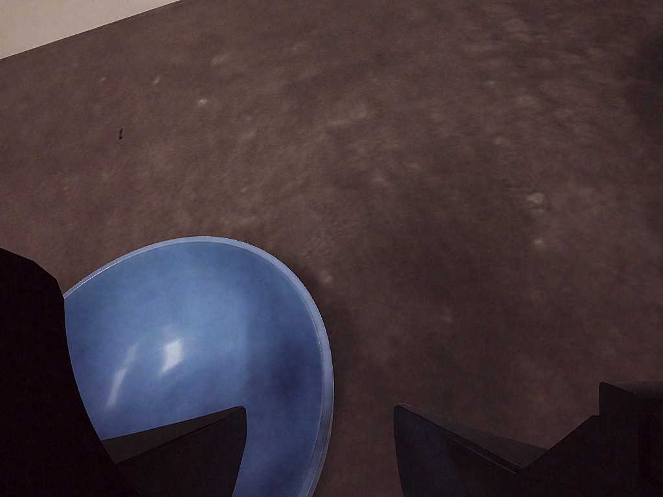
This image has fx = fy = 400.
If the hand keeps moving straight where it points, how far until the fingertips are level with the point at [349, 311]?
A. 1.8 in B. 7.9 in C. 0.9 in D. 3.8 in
D. 3.8 in
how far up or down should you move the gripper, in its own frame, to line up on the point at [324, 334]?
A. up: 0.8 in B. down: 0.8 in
A. up: 0.8 in
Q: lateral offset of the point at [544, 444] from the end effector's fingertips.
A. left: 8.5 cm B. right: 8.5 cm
B. right: 8.5 cm
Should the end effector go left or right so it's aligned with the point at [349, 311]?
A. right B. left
A. right
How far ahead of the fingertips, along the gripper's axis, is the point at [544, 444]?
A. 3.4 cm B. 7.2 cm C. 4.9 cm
C. 4.9 cm
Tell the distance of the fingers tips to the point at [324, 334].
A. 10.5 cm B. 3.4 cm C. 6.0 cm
B. 3.4 cm
